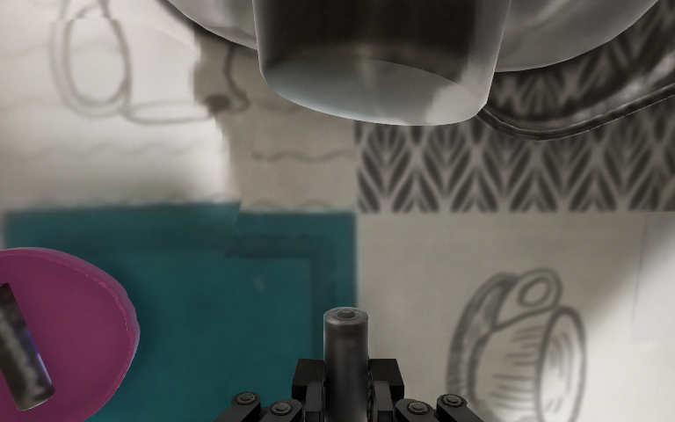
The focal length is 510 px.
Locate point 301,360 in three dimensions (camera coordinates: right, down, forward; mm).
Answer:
(-11, 44, 151)

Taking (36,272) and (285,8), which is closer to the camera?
(285,8)

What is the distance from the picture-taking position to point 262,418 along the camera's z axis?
0.122 m

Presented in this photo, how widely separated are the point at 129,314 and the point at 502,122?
0.502 feet

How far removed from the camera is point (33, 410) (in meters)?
0.206

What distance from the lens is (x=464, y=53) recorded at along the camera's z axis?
0.093 metres

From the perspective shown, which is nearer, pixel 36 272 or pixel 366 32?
pixel 366 32

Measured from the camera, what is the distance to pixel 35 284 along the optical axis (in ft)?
0.644

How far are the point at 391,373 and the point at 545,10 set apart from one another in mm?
103

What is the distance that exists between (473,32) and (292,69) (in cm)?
3.5

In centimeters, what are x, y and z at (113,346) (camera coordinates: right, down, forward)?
(-8.8, 5.3, 20.1)

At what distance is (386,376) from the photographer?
0.141 meters

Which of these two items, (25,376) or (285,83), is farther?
(25,376)

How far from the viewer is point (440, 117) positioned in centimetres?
11.7

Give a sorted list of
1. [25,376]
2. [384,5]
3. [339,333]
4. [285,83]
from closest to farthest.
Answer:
[384,5]
[285,83]
[339,333]
[25,376]

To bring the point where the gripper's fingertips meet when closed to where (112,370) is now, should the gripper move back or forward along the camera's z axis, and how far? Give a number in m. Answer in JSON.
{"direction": "forward", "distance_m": 0.043}

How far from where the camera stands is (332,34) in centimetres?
9.0

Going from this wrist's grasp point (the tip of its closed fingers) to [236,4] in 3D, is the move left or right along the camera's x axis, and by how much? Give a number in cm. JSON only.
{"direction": "left", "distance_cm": 3.0}

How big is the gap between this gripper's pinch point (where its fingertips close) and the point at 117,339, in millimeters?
98

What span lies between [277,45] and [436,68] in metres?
0.030

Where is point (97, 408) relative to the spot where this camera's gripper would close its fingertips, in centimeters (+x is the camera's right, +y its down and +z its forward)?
(-9.4, 2.4, 3.5)

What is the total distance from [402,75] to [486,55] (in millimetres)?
18

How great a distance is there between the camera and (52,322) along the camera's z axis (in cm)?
19.9

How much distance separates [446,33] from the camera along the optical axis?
0.297ft

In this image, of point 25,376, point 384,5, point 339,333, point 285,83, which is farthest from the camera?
point 25,376

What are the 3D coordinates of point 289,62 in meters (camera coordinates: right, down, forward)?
(-0.009, -0.028, 0.097)
